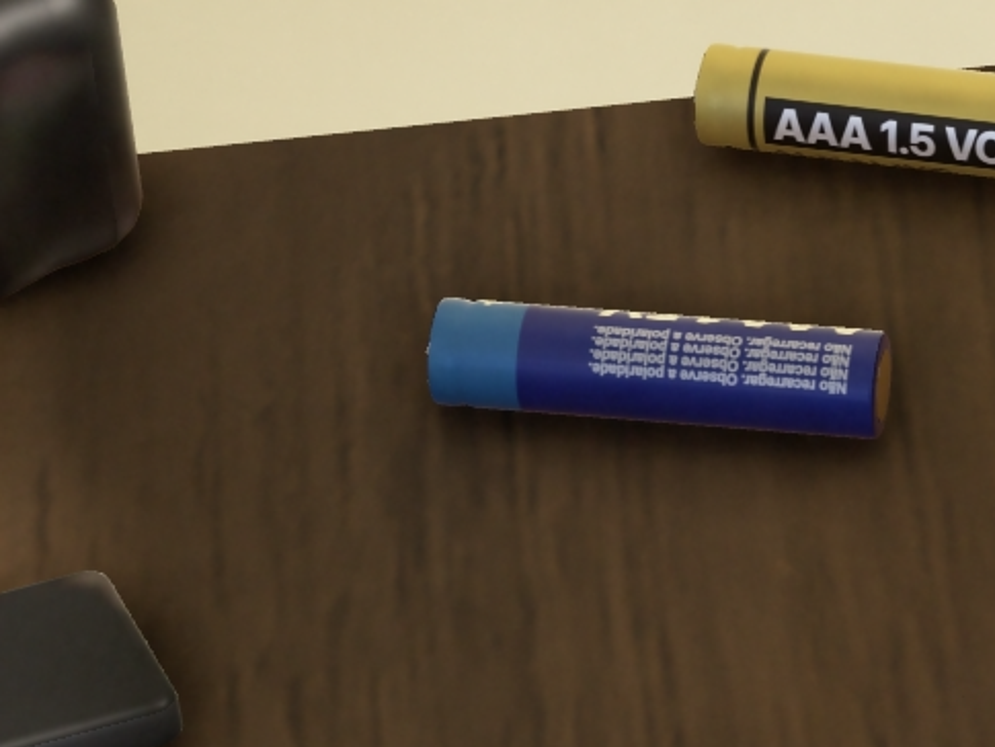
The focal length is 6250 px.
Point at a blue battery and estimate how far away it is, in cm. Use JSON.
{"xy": [751, 356], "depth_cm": 59.0}
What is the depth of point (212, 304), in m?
0.616
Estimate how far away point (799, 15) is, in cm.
131.9
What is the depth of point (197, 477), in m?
0.597
